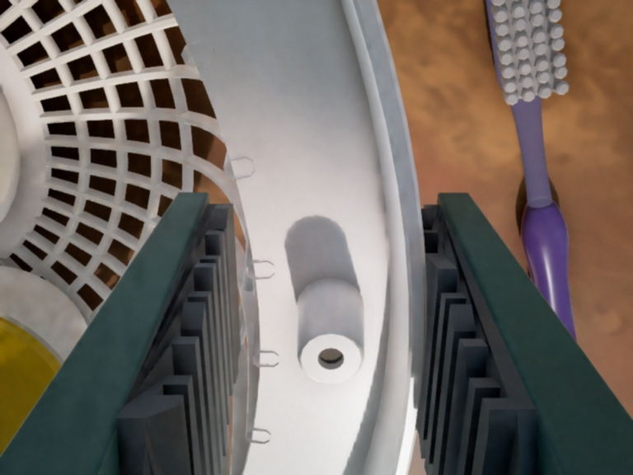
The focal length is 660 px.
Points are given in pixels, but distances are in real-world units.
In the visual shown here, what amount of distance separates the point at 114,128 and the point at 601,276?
0.441 feet

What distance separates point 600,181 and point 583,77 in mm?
28

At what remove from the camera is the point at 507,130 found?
16.6 cm

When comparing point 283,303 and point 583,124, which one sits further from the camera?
point 583,124

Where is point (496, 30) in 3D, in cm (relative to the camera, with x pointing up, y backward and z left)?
(4.4, -14.2, -3.9)

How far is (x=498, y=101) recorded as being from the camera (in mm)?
163

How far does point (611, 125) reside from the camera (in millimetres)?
165

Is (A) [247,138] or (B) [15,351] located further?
(B) [15,351]

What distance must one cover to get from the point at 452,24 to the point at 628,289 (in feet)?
0.295

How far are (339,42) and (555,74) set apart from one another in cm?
9.2

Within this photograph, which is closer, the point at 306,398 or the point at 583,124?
the point at 306,398

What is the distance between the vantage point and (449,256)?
72 millimetres

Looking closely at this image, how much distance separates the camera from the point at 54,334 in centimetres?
15.2

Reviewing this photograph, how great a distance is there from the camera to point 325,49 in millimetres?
70

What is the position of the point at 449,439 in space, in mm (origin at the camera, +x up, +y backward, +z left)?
(-19, -62, -12)

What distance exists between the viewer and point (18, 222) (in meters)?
0.170

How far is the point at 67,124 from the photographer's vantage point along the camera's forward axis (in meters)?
0.164
